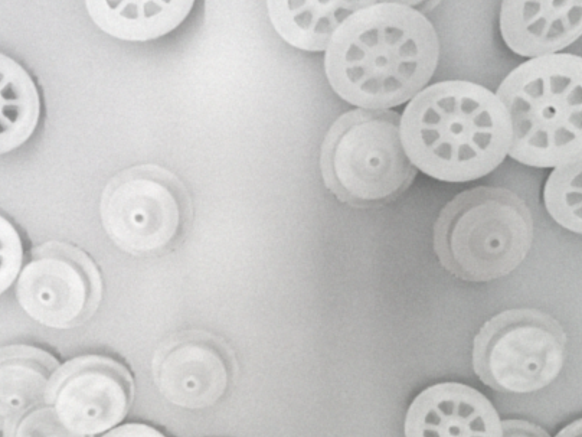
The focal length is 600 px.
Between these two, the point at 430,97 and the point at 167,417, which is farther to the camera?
the point at 167,417

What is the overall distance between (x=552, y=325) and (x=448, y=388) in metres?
0.036

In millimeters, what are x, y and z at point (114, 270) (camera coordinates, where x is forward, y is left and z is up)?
(180, 55, -16)

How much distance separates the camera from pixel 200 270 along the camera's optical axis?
0.591 feet

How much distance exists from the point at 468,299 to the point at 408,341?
0.022 meters

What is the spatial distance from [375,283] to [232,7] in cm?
8.8

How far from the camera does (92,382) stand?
0.174 m

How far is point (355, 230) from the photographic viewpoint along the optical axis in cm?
17.9

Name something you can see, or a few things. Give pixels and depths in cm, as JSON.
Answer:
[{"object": "loose wheel", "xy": [500, 349], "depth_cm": 17.9}]

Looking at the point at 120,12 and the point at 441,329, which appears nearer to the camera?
the point at 120,12

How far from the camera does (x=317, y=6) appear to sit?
0.511 feet

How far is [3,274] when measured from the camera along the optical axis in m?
0.167

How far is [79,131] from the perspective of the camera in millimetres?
171

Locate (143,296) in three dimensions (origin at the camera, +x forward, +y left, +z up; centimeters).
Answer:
(18.2, 4.6, -2.4)

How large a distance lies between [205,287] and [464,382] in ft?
0.284

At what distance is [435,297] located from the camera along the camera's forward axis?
183mm

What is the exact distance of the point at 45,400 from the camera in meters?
0.176
